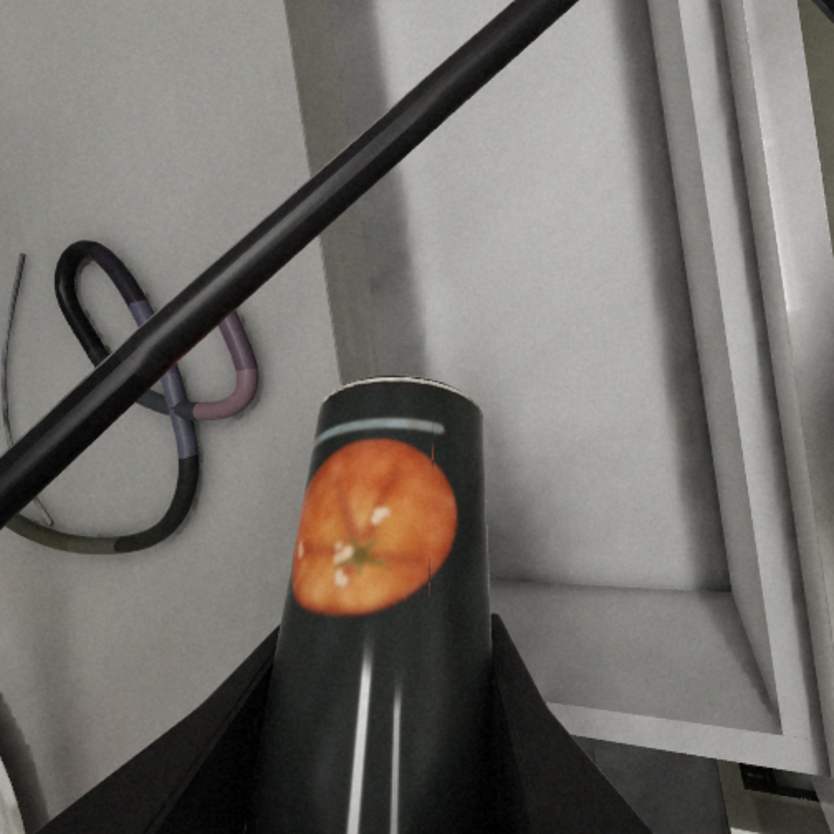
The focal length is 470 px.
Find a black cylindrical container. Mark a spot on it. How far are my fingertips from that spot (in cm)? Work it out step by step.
Where the fingertips would meet: pixel (399, 641), depth ≈ 10.1 cm
Black cylindrical container: pixel (384, 563), depth ≈ 8.0 cm
Forward = object depth - fingertip depth = 8.0 - 10.1 = -2.1 cm
Right of the fingertips ≈ 0.0 cm
Down from the fingertips ≈ -2.6 cm
Distance = sqrt(forward^2 + right^2 + down^2) = sqrt((-2.1)^2 + 0.0^2 + (-2.6)^2) = 3.3 cm
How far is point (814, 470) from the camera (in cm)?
17.9
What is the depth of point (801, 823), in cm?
27.4
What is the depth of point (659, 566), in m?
0.341
